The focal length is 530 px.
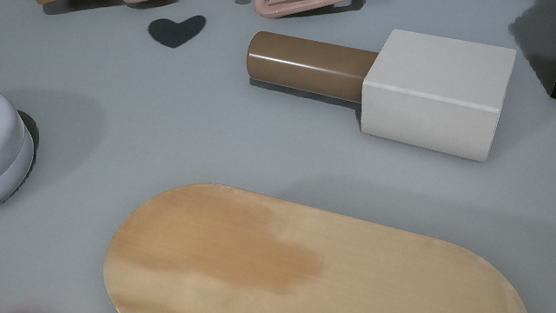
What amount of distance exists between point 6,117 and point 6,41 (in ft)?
0.27

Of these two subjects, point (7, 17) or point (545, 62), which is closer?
point (545, 62)

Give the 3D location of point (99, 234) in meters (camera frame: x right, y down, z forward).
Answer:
(-0.050, 0.022, 0.147)

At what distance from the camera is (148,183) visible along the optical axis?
160 millimetres

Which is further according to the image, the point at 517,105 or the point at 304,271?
the point at 517,105

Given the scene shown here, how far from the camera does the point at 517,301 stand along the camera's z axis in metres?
0.10

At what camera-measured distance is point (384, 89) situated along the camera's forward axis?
0.492 ft

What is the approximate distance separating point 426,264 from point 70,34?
183mm

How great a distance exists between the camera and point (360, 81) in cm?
16.2

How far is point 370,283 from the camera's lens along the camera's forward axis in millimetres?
103

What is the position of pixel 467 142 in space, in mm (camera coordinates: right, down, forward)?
(54, -4, 150)

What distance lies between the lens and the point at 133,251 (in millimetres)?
114

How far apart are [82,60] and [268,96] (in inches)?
3.16

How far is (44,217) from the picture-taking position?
0.15 metres

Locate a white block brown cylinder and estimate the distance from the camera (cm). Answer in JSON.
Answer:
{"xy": [446, 98], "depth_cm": 14.3}

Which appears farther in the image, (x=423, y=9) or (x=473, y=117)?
(x=423, y=9)

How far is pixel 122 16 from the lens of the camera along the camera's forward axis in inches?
9.12

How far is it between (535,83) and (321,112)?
72 millimetres
